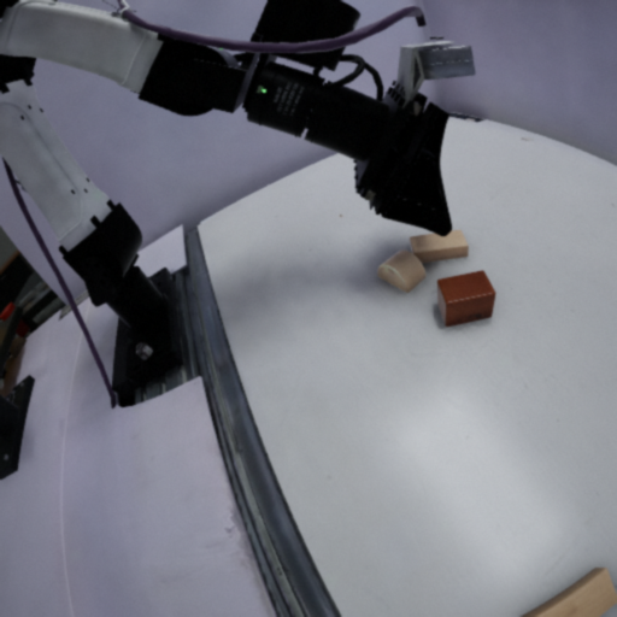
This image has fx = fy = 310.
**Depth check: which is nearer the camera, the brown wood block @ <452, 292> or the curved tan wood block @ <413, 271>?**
brown wood block

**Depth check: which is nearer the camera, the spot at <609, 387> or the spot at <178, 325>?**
spot at <609, 387>

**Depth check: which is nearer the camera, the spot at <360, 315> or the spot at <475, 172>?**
spot at <360, 315>

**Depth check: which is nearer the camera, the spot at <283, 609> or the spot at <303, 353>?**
spot at <283, 609>

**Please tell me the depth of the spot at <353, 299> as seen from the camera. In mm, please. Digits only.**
315

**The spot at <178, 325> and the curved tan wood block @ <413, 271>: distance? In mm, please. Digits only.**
303

